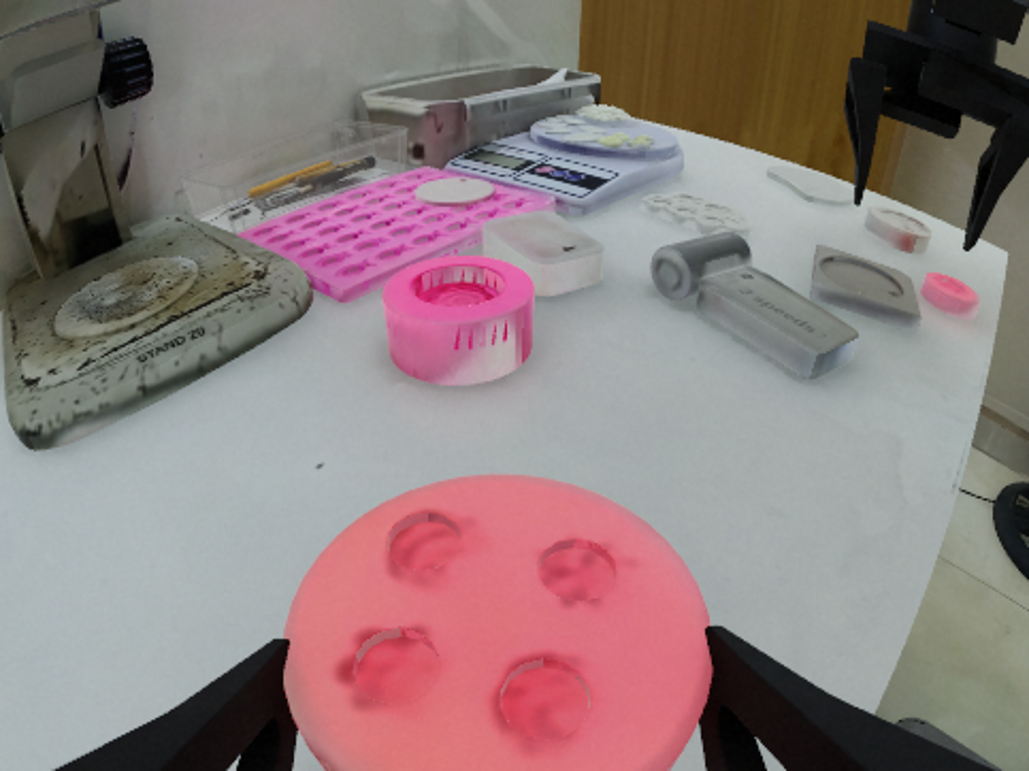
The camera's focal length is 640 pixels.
> Roughly how far is the coral round mold at (580, 616) from the grey handheld fan at (716, 282) in the actual scene?
Options: 19.8 inches | 11.6 inches | 6.7 inches
11.6 inches
> i need the depth for the pink round mold at (474, 326)
Options: 11.1 inches | 19.8 inches | 35.2 inches
11.1 inches
> Is the pink round mold at (474, 326) more than 1 inch in width?
Options: Yes | No
Yes
> Identify whichever of the coral round mold at (580, 616) and the clear tool tray at (373, 156) lies farther from the camera.
Options: the coral round mold | the clear tool tray
the clear tool tray
